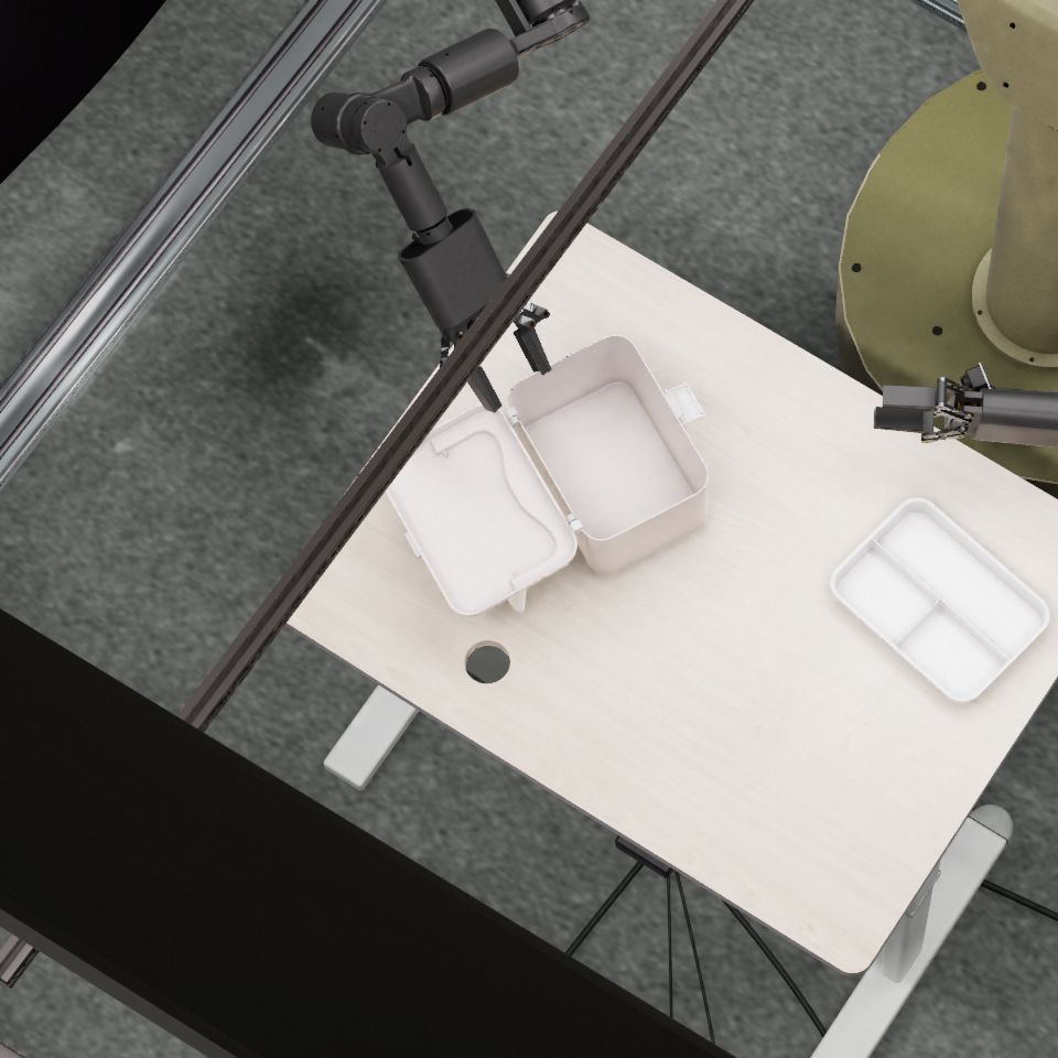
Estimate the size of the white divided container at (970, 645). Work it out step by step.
Physical size ~ 21.8 cm
Edges: (868, 536), (1011, 663)
Size in pixels = sqrt((1011 - 868)**2 + (663 - 536)**2) = 191 px
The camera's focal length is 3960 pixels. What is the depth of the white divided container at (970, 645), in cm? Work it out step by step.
Depth = focal length * physical size / size in pixels = 3960 * 21.8 / 191 = 452.0 cm
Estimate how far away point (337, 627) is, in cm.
444.7
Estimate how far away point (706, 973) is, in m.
4.944
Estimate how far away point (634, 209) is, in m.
5.320
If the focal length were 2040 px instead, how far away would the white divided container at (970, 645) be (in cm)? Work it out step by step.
Depth = focal length * physical size / size in pixels = 2040 * 21.8 / 191 = 232.8 cm
